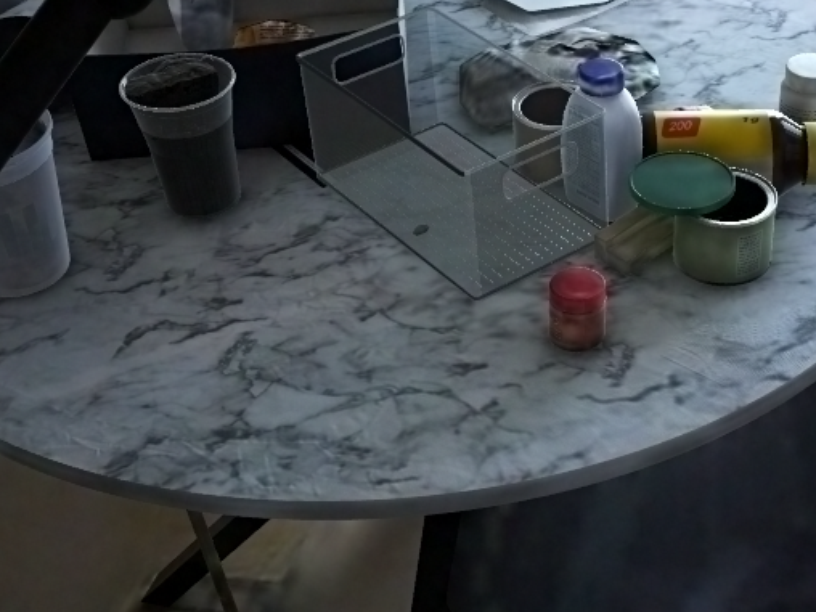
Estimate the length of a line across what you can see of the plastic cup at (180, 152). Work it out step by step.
Physical size ≈ 14.1 cm
Edges: (176, 54), (183, 216)
Apparent size = √((183 - 176)² + (216 - 54)²) = 162 px
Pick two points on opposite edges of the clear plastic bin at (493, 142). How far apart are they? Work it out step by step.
Physical size ≈ 19.2 cm
Edges: (382, 231), (518, 56)
Apparent size = √((518 - 382)² + (231 - 56)²) = 222 px
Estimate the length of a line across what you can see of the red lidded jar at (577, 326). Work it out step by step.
Physical size ≈ 4.5 cm
Edges: (548, 326), (605, 326)
Apparent size = 605 - 548 = 57 px
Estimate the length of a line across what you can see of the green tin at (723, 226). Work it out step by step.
Physical size ≈ 8.0 cm
Edges: (674, 221), (772, 231)
Apparent size = √((772 - 674)² + (231 - 221)²) = 99 px
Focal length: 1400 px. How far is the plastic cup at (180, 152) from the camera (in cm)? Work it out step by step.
Distance from the camera = focal length × physical size / apparent size = 1400 × 14.1 / 162 = 121.9 cm
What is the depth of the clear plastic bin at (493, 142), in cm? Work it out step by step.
Distance from the camera = focal length × physical size / apparent size = 1400 × 19.2 / 222 = 121.1 cm
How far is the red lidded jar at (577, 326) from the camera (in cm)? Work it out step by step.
Distance from the camera = focal length × physical size / apparent size = 1400 × 4.5 / 57 = 110.5 cm
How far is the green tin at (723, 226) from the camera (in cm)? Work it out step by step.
Distance from the camera = focal length × physical size / apparent size = 1400 × 8.0 / 99 = 113.1 cm
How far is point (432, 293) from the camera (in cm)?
116.2
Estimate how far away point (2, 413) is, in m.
1.058
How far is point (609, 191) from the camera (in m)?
1.206
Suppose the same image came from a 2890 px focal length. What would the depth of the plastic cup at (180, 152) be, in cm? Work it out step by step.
Distance from the camera = focal length × physical size / apparent size = 2890 × 14.1 / 162 = 251.5 cm
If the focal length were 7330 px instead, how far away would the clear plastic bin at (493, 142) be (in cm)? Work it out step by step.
Distance from the camera = focal length × physical size / apparent size = 7330 × 19.2 / 222 = 633.9 cm
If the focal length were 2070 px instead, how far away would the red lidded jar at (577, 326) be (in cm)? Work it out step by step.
Distance from the camera = focal length × physical size / apparent size = 2070 × 4.5 / 57 = 163.4 cm
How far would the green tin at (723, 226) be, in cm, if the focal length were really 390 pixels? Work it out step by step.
Distance from the camera = focal length × physical size / apparent size = 390 × 8.0 / 99 = 31.5 cm
